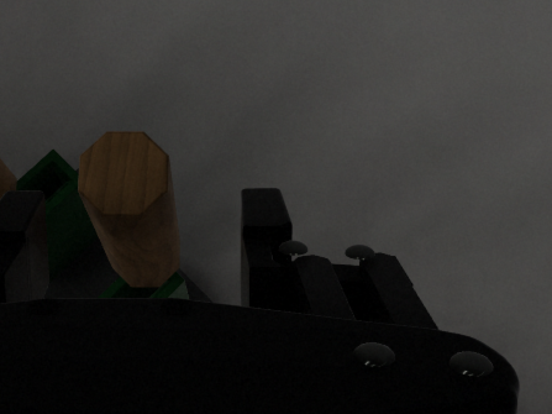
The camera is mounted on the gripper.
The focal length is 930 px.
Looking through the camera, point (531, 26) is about 36 cm away.
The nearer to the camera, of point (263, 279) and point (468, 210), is point (263, 279).
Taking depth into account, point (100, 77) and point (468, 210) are 14 cm apart.
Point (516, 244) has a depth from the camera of 33 cm.
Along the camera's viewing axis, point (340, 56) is 35 cm out.
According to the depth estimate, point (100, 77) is 34 cm from the camera.
